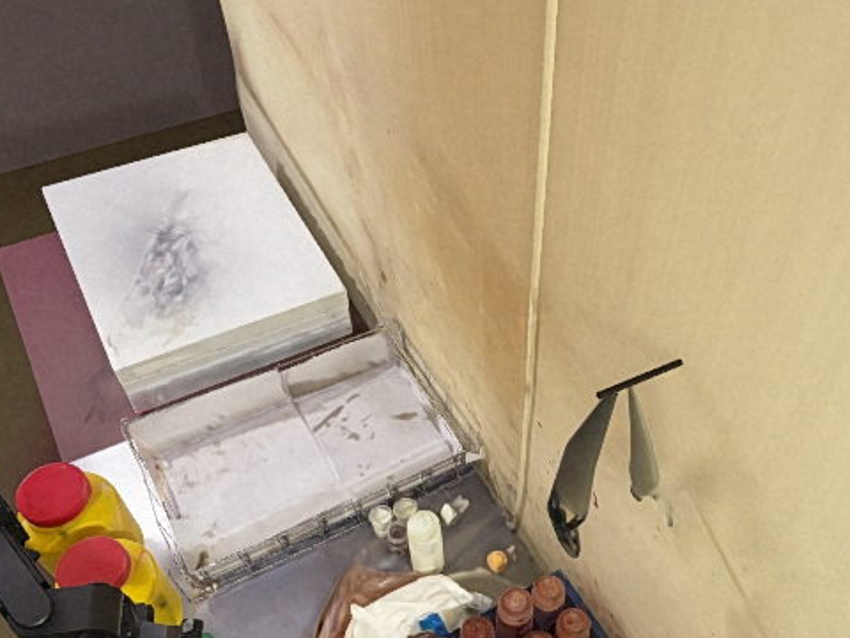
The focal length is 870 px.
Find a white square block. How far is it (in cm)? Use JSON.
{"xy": [167, 261], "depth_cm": 198.2}
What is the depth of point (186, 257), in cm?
199.3
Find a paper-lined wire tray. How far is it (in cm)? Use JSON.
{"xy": [356, 452], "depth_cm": 175.0}
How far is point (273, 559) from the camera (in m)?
1.618
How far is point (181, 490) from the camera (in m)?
1.684
